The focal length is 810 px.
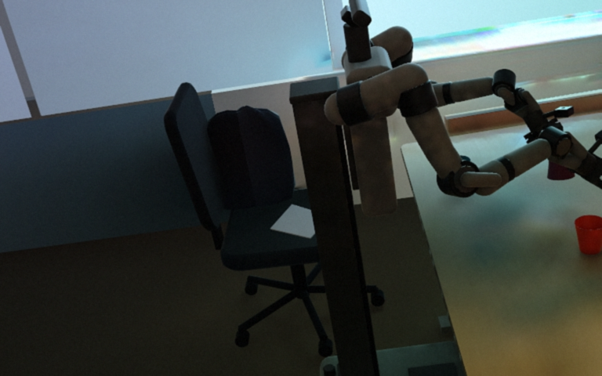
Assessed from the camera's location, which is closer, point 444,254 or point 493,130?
point 444,254

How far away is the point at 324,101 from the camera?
2023 mm

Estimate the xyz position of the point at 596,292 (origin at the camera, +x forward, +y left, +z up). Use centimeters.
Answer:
(195.1, -70.8, -25.1)

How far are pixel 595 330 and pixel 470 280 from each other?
1.132 feet

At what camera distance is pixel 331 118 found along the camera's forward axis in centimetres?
192.1

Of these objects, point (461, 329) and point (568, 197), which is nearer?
point (461, 329)

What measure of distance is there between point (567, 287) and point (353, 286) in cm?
58.2

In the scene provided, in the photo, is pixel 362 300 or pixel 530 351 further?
pixel 362 300

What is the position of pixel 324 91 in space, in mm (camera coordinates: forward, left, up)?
(2017, -57, 240)

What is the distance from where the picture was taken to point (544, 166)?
2548mm

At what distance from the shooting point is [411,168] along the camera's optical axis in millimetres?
2686

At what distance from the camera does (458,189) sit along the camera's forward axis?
189.8 cm

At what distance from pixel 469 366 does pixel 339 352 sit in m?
0.648

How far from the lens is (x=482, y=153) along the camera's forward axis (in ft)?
8.854

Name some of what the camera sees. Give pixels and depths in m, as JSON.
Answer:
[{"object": "red plastic cup", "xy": [591, 234], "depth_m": 2.050}]

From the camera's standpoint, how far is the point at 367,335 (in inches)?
92.77

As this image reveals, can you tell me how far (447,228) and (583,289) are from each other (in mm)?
457

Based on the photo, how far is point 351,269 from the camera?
88.63 inches
